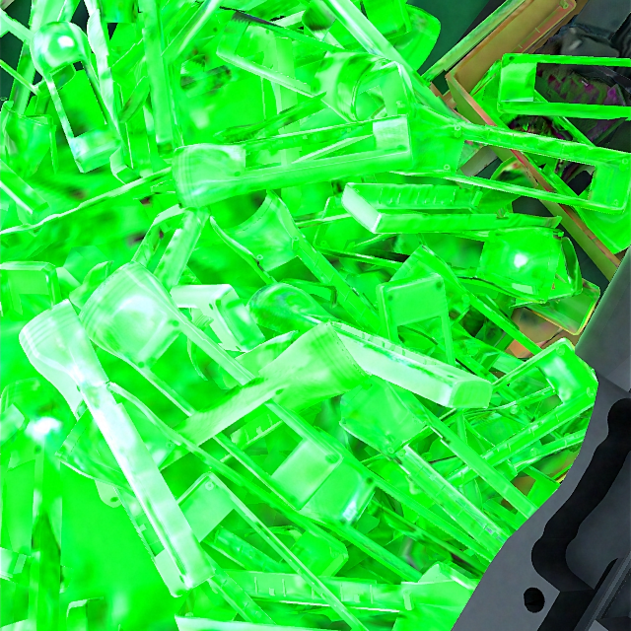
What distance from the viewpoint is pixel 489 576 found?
242mm

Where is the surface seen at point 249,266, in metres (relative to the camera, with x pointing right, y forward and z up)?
(-0.047, 0.684, 0.035)

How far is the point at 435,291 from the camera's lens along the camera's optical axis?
0.578 meters

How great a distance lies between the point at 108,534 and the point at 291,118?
0.345 metres

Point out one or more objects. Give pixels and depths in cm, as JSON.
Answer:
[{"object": "green housing", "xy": [520, 72], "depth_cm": 67.2}, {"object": "cardboard box", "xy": [455, 79], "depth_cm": 68.8}]

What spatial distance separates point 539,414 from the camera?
0.646 m

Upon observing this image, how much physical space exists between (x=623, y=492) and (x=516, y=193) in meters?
0.434

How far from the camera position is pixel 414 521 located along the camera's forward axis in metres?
0.586

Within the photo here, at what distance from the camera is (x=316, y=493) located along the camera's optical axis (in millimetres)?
548

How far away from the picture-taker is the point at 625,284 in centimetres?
21.6

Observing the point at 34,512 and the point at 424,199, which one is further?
the point at 424,199

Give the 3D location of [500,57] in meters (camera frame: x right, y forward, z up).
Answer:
(0.140, 0.718, 0.195)

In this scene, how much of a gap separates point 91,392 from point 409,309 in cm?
19.5

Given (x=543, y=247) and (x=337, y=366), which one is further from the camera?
(x=543, y=247)

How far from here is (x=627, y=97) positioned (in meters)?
0.678

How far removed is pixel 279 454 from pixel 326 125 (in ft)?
0.961

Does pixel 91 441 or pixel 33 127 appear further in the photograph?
pixel 33 127

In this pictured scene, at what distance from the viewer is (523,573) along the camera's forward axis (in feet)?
0.775
